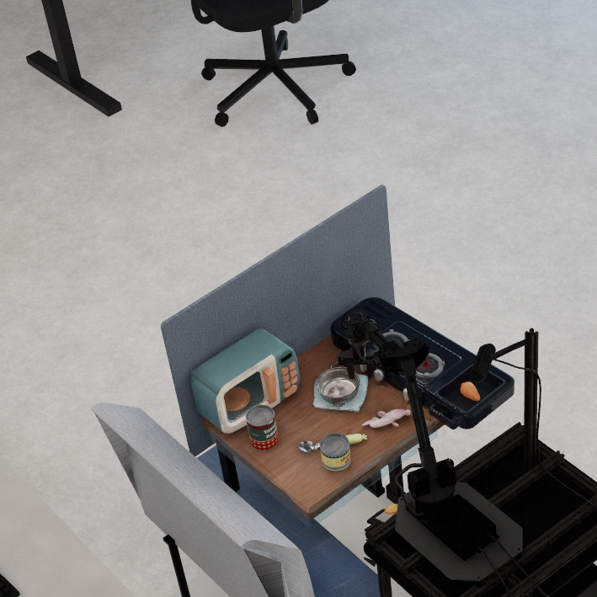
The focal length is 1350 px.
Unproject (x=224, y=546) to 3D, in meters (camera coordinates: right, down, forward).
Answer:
(-0.163, 0.545, 2.968)

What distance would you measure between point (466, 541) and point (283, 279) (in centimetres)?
76.3

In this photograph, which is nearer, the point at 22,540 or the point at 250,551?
the point at 250,551

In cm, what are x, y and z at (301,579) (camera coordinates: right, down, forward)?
(0.5, 58.7, 281.6)

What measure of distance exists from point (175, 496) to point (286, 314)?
505 millimetres

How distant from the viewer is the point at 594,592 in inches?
119.89

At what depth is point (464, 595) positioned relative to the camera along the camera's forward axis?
2.748m

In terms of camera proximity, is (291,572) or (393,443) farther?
(393,443)

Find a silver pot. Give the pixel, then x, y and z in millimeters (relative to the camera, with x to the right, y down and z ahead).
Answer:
[333,392], at (81, 220, 3163)

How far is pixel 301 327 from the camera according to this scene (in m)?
3.275

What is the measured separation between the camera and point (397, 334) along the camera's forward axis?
3.223m

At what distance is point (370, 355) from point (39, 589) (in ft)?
2.928

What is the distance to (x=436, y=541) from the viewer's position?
2.834 metres

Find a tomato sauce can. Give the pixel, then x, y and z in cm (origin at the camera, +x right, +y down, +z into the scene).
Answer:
(263, 420), at (-7.9, 27.3, 302.4)

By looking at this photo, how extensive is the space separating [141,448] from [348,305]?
69.7cm

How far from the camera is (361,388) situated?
3.164 meters

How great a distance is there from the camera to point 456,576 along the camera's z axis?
9.050 ft

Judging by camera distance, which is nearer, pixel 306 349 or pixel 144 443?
pixel 144 443

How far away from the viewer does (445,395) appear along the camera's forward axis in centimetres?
310.3
